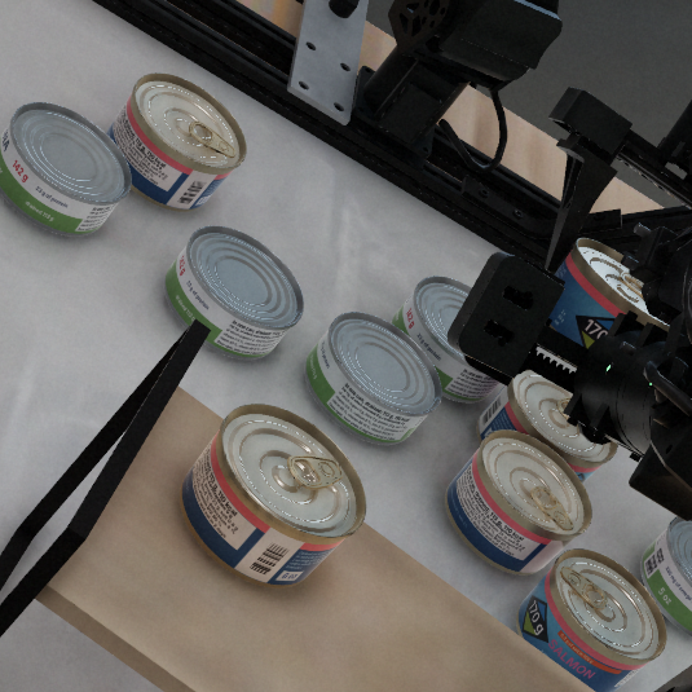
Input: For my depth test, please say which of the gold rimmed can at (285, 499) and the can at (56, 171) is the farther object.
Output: the can
